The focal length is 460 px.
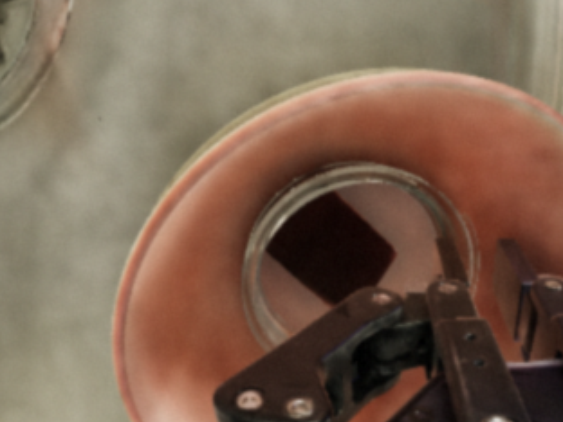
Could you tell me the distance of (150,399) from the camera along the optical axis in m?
0.115

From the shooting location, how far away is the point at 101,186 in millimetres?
179

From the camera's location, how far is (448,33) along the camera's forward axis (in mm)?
165

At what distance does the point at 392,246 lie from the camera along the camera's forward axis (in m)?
0.163

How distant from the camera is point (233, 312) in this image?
16.8cm

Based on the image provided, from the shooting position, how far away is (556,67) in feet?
0.531

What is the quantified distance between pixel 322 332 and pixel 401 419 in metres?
0.031

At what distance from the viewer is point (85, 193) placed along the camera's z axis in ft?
0.589

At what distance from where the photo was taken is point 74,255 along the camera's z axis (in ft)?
0.614

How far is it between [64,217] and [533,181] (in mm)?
180

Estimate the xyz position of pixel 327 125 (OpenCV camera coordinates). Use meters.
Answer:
(0.014, -0.026, 0.137)

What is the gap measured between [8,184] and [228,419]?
0.501 ft

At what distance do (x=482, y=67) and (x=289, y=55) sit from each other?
79mm

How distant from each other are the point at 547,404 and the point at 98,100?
176 millimetres

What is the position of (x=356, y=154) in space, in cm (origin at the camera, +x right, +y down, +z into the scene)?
(2.6, -2.0, 15.8)

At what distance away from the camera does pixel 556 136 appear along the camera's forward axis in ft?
0.315

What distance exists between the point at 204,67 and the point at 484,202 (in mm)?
117

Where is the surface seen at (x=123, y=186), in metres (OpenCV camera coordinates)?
(-0.065, -0.010, 0.180)
